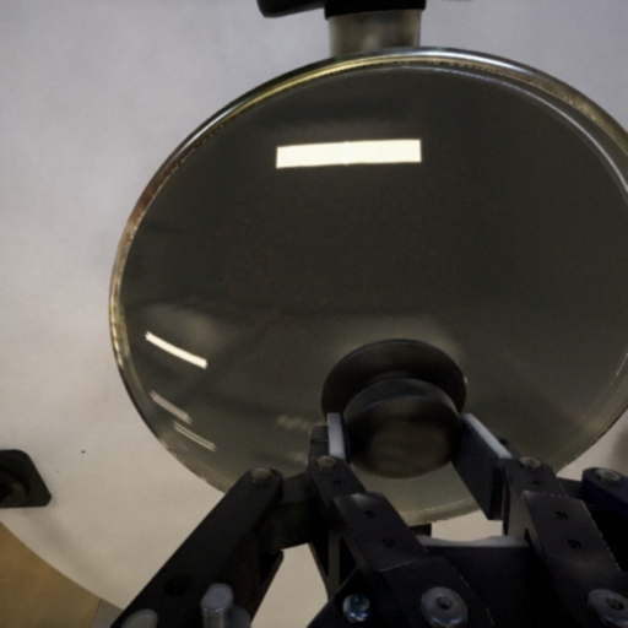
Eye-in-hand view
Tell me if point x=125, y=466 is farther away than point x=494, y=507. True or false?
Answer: true
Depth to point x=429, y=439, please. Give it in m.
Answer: 0.143 metres
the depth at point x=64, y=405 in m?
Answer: 0.356 metres
